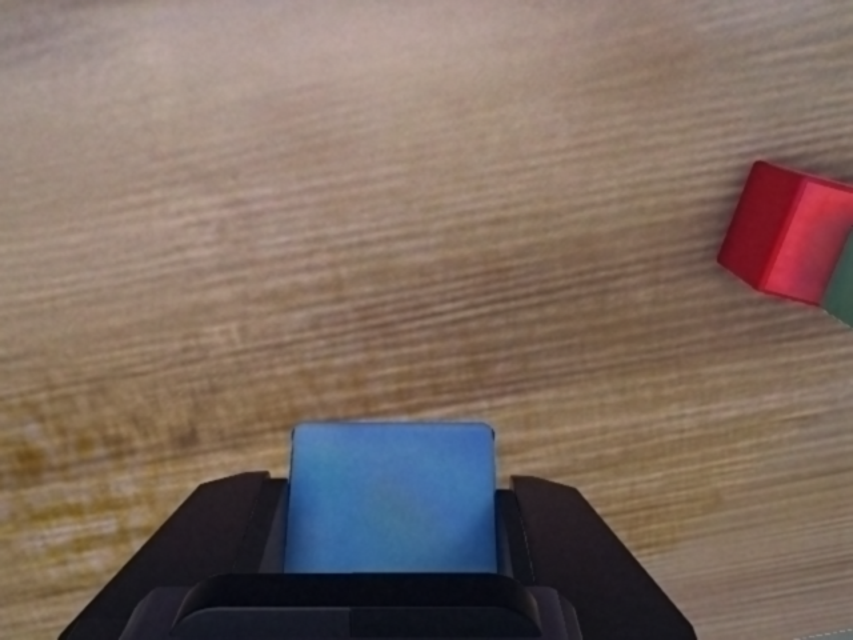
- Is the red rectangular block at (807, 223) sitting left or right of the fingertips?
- right
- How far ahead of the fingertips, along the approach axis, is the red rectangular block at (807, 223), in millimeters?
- roughly 81 mm
